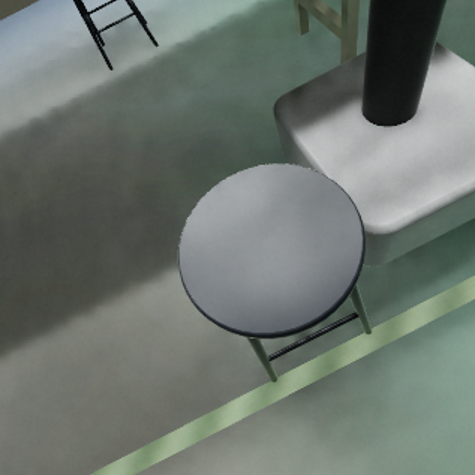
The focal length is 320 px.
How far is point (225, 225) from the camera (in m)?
0.533
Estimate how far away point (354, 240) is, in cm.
46.6
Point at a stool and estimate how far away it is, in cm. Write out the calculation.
Position in the image: (304, 233)
Opposite edges: (196, 307), (362, 223)
Size in pixels = sqrt((362 - 196)^2 + (307 - 223)^2) = 186 px
Physical size: about 27.7 cm
Distance = focal length * physical size / size in pixels = 320 * 27.7 / 186 = 47.7 cm
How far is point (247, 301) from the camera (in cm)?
46.3
